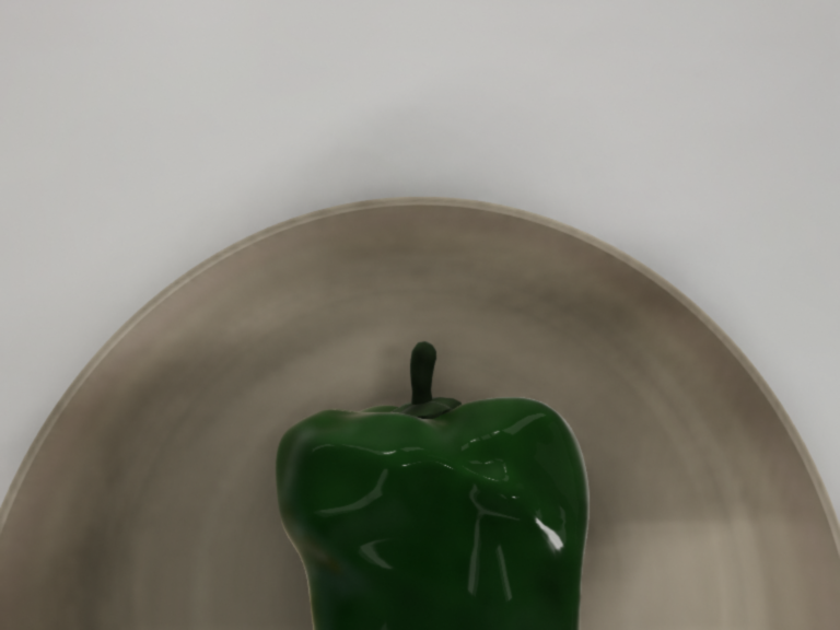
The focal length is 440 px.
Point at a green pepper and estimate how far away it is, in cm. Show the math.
Position in the image: (494, 540)
Edge pixels: (275, 485), (588, 485)
Apparent size = 588 - 275 = 313 px
Actual size ≈ 6.1 cm
Depth = focal length · actual size / apparent size = 440 · 6.1 / 313 = 8.6 cm
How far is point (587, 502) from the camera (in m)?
0.08
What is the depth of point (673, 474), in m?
0.14
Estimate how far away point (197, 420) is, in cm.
14.3
